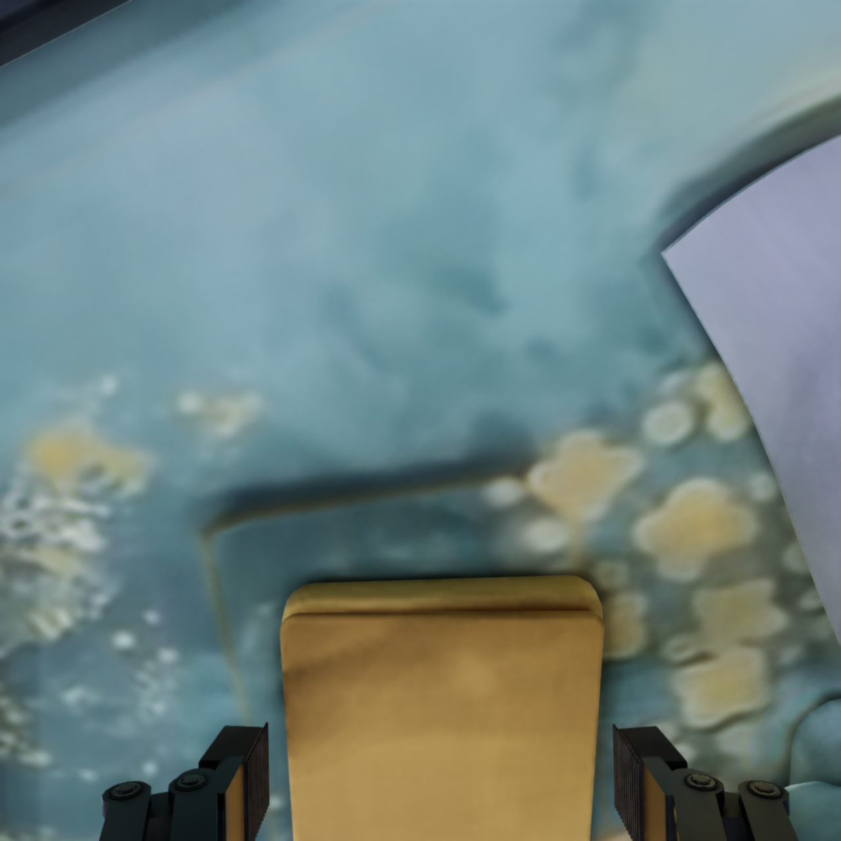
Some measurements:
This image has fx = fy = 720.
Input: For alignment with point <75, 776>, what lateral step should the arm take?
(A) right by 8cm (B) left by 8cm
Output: (B)
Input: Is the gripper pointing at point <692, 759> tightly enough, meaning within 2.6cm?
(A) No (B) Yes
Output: (A)
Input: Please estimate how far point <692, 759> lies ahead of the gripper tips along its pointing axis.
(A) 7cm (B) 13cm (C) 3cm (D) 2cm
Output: (D)
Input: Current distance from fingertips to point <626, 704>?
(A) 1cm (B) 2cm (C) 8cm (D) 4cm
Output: (D)
